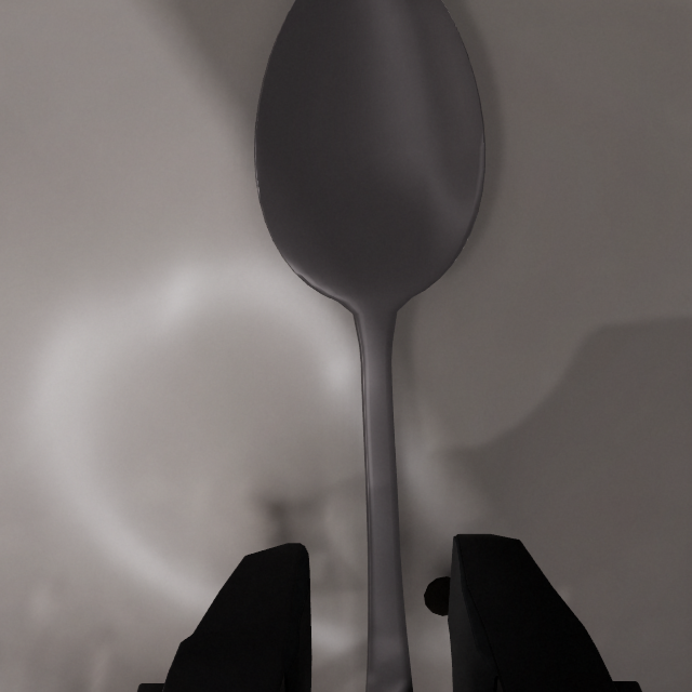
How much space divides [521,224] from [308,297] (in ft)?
0.136

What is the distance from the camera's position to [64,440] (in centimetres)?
13.8

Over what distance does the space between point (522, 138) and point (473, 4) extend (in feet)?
0.080

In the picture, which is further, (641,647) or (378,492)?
(641,647)

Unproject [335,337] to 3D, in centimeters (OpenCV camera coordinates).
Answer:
(-0.2, -0.2, 14.1)

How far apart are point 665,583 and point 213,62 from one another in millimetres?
134

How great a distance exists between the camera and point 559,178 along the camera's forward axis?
13.8 centimetres

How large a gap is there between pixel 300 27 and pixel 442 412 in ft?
0.239

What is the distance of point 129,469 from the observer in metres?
0.142

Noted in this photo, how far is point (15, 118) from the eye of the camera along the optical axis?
119mm

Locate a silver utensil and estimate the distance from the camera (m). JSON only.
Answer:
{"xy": [330, 105], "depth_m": 0.129}

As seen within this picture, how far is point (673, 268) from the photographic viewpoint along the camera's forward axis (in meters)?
0.144

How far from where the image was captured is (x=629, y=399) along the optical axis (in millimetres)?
149

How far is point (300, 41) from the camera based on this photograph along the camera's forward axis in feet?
0.405

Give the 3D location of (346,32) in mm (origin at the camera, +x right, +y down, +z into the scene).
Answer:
(0, -52, 126)

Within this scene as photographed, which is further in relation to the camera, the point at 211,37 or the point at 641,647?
the point at 641,647

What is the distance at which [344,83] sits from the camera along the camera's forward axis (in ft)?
0.421
